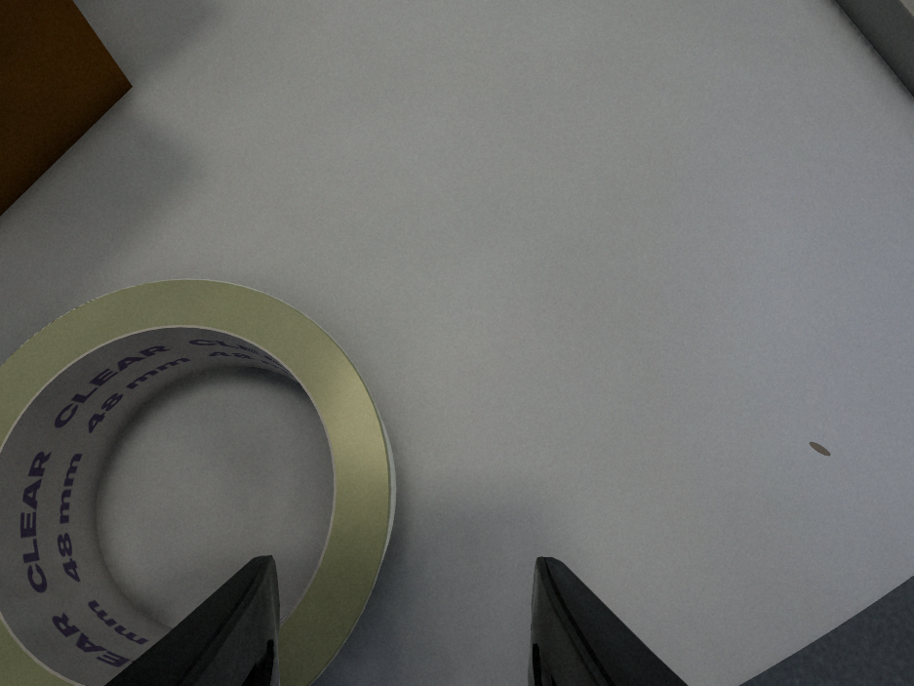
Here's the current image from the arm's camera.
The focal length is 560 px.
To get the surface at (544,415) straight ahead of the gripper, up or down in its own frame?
down
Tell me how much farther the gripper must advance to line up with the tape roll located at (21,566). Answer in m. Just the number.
0.032
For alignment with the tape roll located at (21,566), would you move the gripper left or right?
left
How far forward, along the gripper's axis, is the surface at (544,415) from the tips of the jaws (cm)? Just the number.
8.4
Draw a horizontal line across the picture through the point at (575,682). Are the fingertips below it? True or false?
false
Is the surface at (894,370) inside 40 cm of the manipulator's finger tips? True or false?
true
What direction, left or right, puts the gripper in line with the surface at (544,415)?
right
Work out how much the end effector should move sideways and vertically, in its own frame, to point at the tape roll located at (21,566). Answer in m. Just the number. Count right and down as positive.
[-0.089, 0.025]
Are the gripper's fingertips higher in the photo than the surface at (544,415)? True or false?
false
